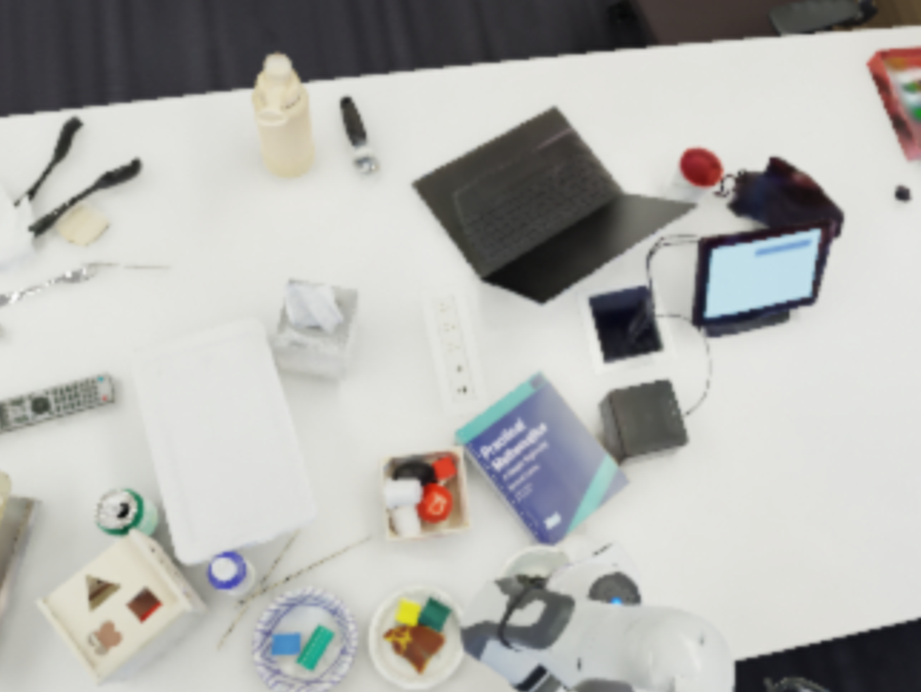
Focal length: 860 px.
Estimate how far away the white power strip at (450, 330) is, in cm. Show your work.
Physical size ~ 23.5 cm
Edge pixels: (441, 286), (467, 414)
Size in pixels = sqrt((467 - 441)**2 + (414 - 286)**2) = 131 px
Distance from the camera = focal length * physical size / size in pixels = 860 * 23.5 / 131 = 154.3 cm
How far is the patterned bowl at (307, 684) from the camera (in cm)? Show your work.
Physical size ~ 15.1 cm
Edge pixels: (251, 641), (357, 641)
Size in pixels = 357 - 251 = 106 px
Distance from the camera = focal length * physical size / size in pixels = 860 * 15.1 / 106 = 122.5 cm
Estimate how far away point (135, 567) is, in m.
1.173
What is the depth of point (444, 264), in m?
1.559
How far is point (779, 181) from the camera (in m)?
1.619
